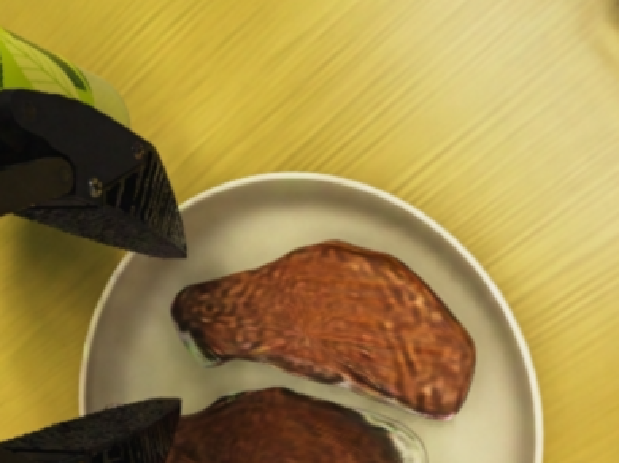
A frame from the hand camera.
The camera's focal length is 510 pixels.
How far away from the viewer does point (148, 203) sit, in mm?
157

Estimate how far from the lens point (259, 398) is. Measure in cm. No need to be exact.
24

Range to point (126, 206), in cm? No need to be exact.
15

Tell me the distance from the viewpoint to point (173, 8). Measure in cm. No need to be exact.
28

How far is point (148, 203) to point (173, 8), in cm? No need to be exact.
17

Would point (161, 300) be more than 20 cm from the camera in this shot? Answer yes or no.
yes

